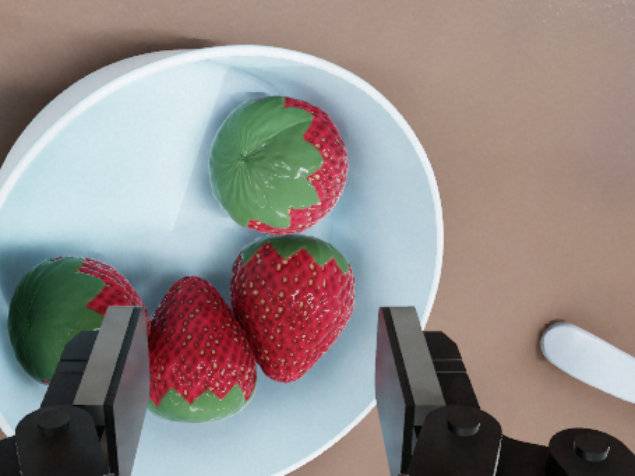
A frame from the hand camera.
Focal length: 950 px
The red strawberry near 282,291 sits 9.6 inches from the camera.
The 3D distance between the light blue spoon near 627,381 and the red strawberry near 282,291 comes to 6.4 inches.
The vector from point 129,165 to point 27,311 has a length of 1.8 inches.
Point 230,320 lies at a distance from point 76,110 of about 3.3 inches.
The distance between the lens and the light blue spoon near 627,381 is 13.7 inches.
